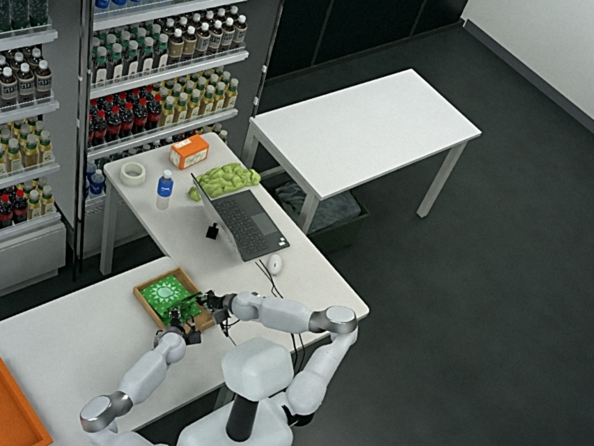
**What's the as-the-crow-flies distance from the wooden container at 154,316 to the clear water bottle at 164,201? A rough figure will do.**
~56 centimeters

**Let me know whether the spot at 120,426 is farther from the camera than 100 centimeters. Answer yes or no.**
yes

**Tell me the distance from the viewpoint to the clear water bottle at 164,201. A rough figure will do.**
~307 centimeters

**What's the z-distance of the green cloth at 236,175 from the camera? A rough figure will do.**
~330 centimeters

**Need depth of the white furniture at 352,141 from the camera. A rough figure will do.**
~374 centimeters

